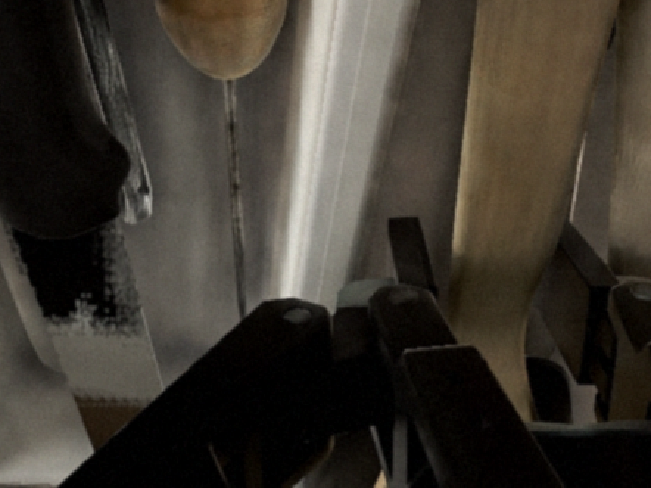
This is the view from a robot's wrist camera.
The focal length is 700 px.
**Question:** Give the lateral move that would center the gripper on point (x=211, y=199).
**Answer:** left 68mm

**Question:** Relative to the hand, does point (x=68, y=457) fall on the left or right?
**Answer:** left

**Question:** Measured only along the gripper's pointing direction, how far away from the fingertips is point (x=68, y=457)?
**Answer:** 18mm

**Question:** Robot, how far forward along the gripper's axis is point (x=460, y=109) from your fingertips?
**Answer:** 19mm

**Question:** What is the forward (approach-axis) distance from the jaw tips to point (x=211, y=199)?
**Answer:** 30mm

**Question:** Please give the horizontal and the vertical move that line up the jaws with point (x=460, y=109).
**Answer:** left 2mm, up 30mm

